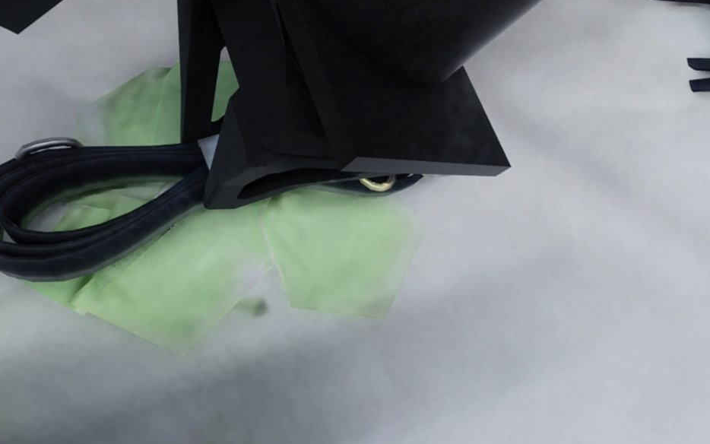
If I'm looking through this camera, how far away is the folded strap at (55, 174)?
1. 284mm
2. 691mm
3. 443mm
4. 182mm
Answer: 4
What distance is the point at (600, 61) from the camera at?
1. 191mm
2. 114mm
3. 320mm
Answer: 3
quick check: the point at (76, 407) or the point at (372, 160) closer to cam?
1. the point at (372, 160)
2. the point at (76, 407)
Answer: 1
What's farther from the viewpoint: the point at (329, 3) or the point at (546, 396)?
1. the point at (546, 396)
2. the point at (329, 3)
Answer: 1
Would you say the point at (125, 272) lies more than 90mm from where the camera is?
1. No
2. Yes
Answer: 2
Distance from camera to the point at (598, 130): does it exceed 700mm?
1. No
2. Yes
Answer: 1
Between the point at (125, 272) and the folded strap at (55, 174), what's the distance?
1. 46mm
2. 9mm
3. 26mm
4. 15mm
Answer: 1
